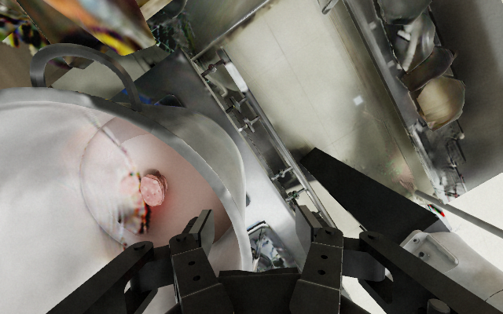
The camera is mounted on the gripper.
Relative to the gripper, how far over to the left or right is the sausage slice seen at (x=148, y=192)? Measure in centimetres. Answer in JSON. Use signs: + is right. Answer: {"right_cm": -19.5}
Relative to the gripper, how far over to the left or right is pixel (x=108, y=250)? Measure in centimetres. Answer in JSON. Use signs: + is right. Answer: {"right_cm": -29.1}
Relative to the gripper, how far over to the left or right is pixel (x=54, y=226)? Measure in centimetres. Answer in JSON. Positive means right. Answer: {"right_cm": -34.2}
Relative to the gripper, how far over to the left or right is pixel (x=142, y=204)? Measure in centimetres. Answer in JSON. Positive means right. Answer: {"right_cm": -22.5}
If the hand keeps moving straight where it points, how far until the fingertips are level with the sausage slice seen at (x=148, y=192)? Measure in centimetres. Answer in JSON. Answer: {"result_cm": 24.6}
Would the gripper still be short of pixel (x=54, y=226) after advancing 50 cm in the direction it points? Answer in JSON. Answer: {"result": false}
